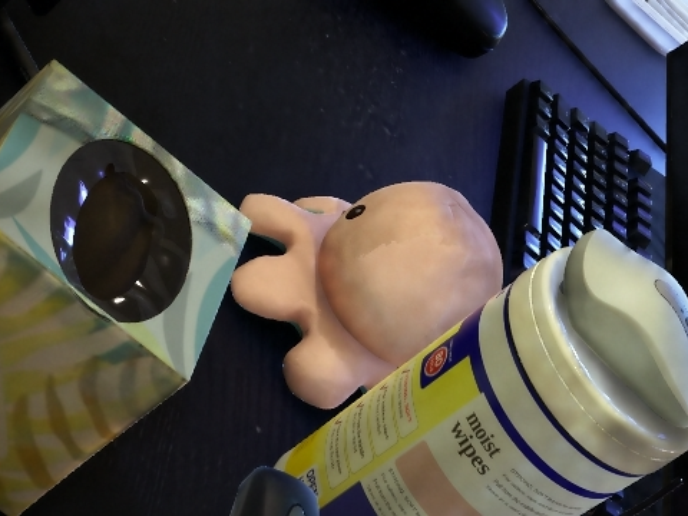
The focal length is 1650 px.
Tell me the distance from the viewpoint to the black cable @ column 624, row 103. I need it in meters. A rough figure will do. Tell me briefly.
The black cable @ column 624, row 103 sits about 1.45 meters away.
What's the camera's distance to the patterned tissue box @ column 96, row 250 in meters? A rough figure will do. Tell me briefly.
It's 0.71 meters away.
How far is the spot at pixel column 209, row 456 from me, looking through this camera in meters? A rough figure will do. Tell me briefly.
That's 0.85 meters.
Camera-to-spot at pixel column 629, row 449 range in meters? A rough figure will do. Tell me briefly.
It's roughly 0.73 meters from the lens.
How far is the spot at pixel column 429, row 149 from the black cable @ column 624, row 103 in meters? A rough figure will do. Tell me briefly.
The distance is about 0.33 meters.
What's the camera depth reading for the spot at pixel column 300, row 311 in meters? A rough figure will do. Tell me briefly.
Its depth is about 0.92 meters.
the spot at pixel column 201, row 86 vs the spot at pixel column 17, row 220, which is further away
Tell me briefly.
The spot at pixel column 201, row 86 is farther.
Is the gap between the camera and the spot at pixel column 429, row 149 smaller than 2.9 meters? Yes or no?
yes
